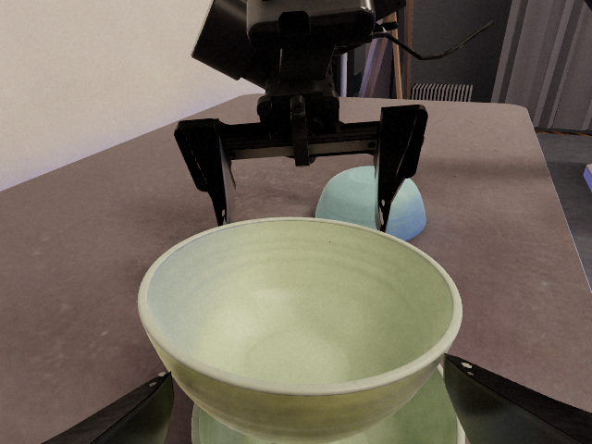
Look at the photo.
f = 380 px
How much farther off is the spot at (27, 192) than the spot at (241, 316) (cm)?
By about 37.6 centimeters.
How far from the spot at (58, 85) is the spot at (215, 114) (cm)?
Close to 38.5 centimeters.
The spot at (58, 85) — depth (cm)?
Roughly 65.9 centimeters.
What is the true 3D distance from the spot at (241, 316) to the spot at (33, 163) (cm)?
It's about 61.9 centimeters.
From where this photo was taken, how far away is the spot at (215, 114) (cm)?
That's 98.3 centimeters.
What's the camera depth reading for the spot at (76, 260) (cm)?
Roughly 41.6 centimeters from the viewpoint.
